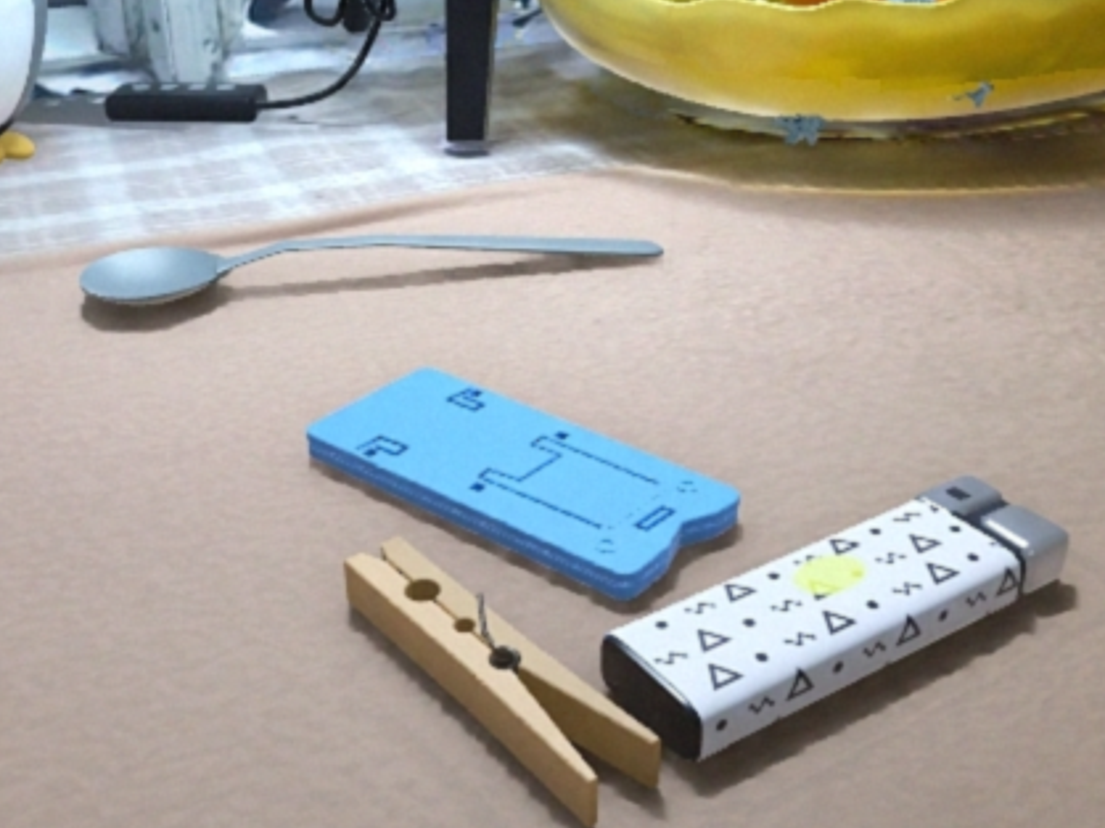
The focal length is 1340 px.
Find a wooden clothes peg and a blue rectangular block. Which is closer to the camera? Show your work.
Wooden clothes peg: pixel (522, 697), depth ≈ 19.4 cm
Blue rectangular block: pixel (553, 517), depth ≈ 24.0 cm
Compare the depths: 19.4 < 24.0
Closer: wooden clothes peg
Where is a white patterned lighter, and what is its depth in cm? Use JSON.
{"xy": [878, 607], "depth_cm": 20.7}
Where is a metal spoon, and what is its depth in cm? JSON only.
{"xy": [144, 265], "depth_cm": 35.4}
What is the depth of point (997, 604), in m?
0.219
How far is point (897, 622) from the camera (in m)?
0.206
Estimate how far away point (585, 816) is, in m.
0.183
